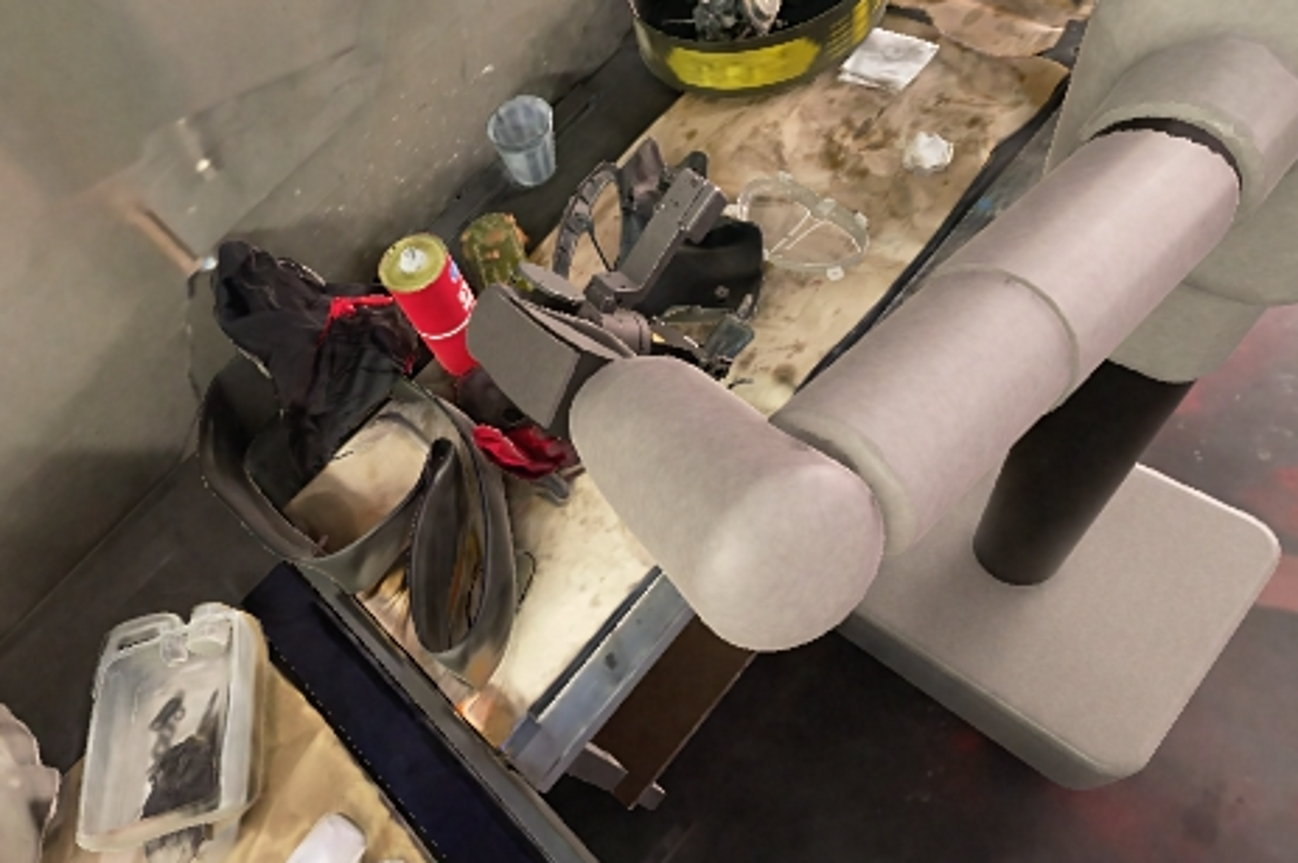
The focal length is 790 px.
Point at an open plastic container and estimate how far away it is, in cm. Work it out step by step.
Pixel: (220, 687)
Endpoints: (167, 834), (179, 616)
Apparent size = √((179 - 167)² + (834 - 616)²) = 218 px
True size ≈ 24.5 cm
Distance = focal length · true size / apparent size = 790 · 24.5 / 218 = 88.8 cm
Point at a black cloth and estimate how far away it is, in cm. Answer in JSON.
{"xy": [349, 340], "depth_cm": 97.8}
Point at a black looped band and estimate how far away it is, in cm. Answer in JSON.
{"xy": [441, 556], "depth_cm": 88.5}
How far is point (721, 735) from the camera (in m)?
1.521
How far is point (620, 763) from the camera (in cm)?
122.1
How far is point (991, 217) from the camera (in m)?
0.942
